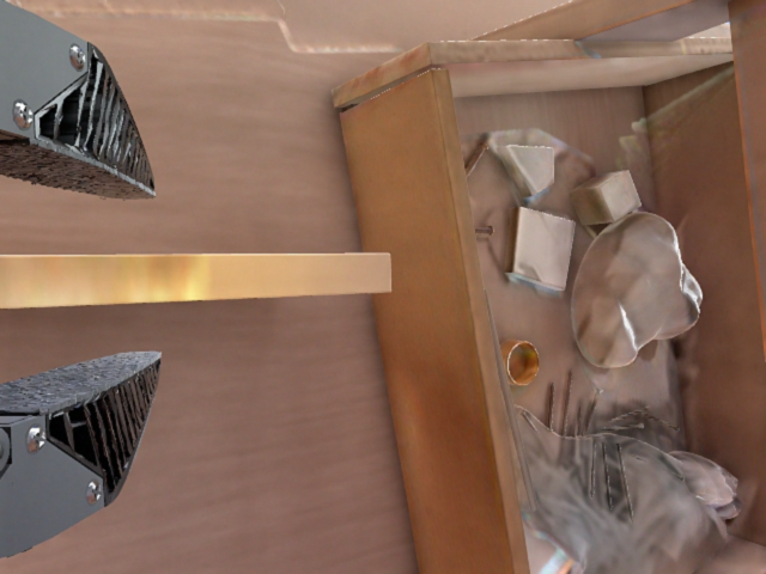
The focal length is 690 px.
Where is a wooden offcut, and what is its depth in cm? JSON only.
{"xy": [168, 276], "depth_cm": 22.3}
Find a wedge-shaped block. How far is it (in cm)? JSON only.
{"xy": [537, 165], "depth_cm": 43.8}
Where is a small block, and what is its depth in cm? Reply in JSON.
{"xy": [588, 200], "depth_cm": 45.6}
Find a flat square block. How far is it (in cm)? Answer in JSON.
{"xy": [546, 263], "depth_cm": 44.4}
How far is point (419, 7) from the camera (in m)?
0.415
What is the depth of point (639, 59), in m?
0.382
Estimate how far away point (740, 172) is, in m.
0.461
